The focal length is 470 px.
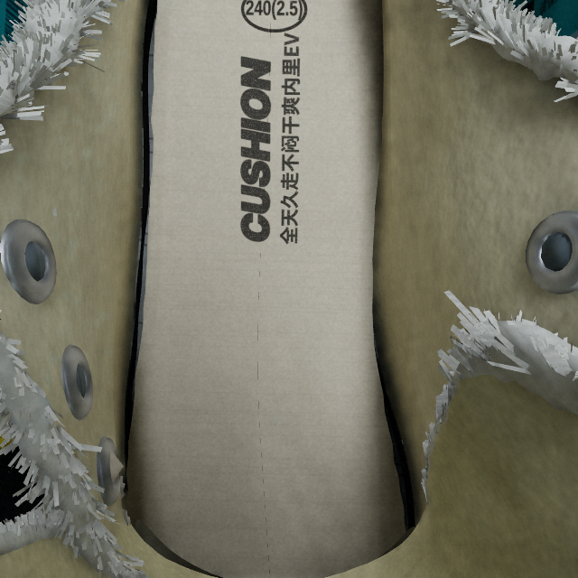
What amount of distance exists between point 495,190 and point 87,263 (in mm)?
70

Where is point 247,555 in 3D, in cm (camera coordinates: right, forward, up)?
(-1.2, 13.7, -7.8)

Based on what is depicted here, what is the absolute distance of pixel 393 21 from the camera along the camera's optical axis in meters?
0.11

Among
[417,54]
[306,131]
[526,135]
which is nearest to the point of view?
[526,135]

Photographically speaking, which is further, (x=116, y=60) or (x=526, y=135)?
(x=116, y=60)

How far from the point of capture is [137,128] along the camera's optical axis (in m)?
0.13

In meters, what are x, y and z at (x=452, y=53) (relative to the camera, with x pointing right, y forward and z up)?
(0.030, 0.087, 0.043)

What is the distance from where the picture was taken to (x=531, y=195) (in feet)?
0.22

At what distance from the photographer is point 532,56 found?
6.7 cm

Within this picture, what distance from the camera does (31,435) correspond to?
0.05 m

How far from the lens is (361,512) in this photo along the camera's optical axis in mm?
138

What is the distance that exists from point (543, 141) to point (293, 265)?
77 mm

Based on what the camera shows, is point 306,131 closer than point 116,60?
No

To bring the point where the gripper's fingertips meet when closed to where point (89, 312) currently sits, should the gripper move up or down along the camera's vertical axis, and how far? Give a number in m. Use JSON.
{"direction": "up", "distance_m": 0.028}

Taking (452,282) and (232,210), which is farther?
(232,210)

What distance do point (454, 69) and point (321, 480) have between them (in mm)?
112

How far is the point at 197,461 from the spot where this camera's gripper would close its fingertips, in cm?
5.2

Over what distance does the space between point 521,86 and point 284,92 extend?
0.07 metres

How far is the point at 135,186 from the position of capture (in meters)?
0.13

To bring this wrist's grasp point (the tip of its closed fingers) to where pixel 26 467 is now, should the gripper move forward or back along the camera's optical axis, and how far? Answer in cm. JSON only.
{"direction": "back", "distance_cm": 4.3}

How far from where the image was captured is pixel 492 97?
7.7 centimetres

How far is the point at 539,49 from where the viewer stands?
66 mm

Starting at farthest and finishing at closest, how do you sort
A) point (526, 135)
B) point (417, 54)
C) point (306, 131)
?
point (306, 131) > point (417, 54) > point (526, 135)

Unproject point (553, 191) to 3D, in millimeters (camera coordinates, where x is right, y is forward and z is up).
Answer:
(36, 64, 13)

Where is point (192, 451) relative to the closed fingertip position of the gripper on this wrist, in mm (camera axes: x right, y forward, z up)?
(-25, 42, -16)

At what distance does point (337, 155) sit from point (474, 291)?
6.5 cm

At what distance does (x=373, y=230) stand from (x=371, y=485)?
0.07 meters
